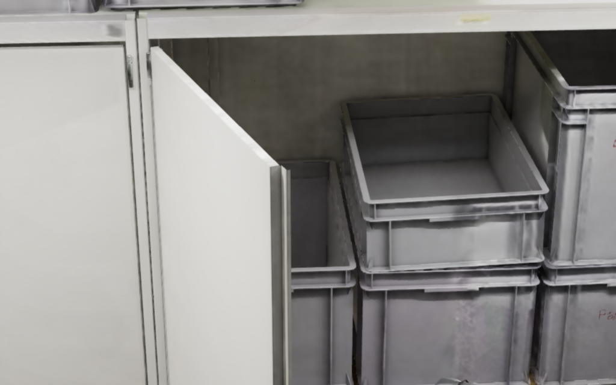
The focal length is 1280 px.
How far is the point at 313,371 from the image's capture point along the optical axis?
2.931 m

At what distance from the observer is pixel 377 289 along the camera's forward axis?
281.6 centimetres

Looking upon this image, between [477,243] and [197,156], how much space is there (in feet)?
2.485

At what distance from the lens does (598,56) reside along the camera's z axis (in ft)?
10.600

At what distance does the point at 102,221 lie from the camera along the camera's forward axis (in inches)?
104.65

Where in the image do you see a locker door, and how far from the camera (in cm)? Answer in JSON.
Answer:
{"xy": [231, 239], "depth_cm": 222.7}

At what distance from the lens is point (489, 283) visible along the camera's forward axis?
9.310 feet

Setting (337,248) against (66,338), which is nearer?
(66,338)

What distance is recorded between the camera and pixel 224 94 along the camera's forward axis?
325.5 centimetres

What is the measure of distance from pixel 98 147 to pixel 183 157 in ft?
0.828

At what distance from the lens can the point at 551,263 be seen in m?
2.820

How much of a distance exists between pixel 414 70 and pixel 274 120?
38.0 centimetres

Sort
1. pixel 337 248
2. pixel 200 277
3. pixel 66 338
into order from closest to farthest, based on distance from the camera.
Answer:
pixel 200 277 < pixel 66 338 < pixel 337 248

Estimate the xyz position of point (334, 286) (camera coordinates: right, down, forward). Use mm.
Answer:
(58, 206, 2823)

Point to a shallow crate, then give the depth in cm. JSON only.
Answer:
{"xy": [420, 206], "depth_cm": 274.7}

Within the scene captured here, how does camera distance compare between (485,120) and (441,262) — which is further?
(485,120)

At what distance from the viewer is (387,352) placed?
290.5 centimetres

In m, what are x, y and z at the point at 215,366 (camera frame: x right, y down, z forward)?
(-0.179, 0.333, 2.466)

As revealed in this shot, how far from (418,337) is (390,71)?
0.731 metres
